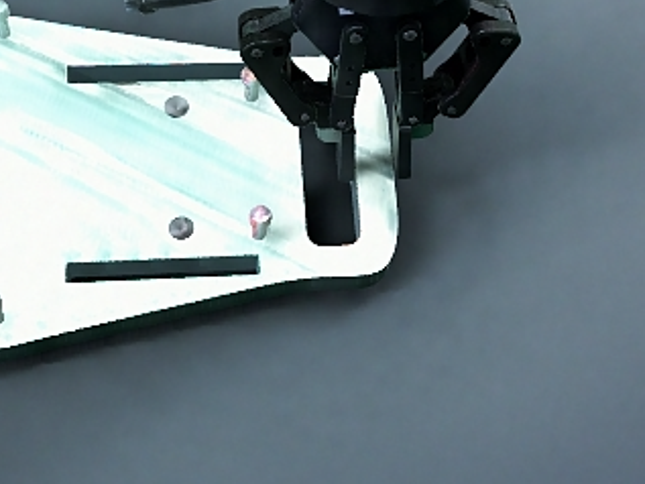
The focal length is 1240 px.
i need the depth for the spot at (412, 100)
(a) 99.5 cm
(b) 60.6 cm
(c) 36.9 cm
(b)

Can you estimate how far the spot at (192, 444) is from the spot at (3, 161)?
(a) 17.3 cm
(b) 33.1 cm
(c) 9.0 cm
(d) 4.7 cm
(a)

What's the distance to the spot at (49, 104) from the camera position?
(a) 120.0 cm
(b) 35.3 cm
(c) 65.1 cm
(c)

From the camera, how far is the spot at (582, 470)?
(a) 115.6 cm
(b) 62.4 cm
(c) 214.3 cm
(b)

